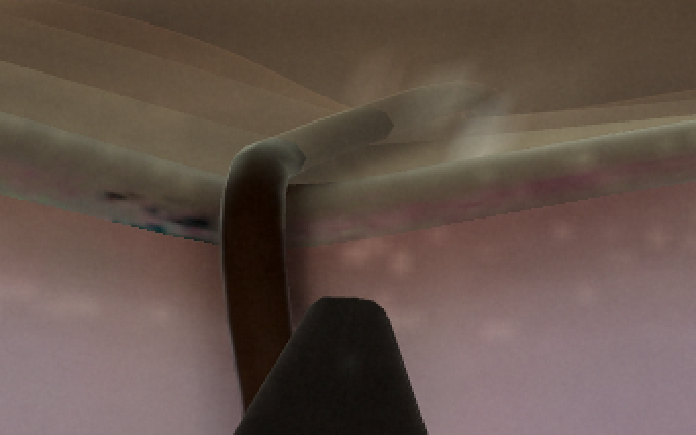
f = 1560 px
depth reading for the spot at pixel (527, 295) (centimetres)	14.2
true distance the spot at pixel (174, 170) to the spot at pixel (47, 431) (centimetres)	3.0
the spot at pixel (337, 182) depth (centimetres)	16.3
distance from camera to the spot at pixel (47, 431) (centimetres)	15.8
dist the spot at pixel (548, 370) to the spot at pixel (292, 297) (centimetres)	2.5
depth of the spot at pixel (292, 297) (centimetres)	14.9
estimated depth of the spot at pixel (548, 370) (centimetres)	14.4
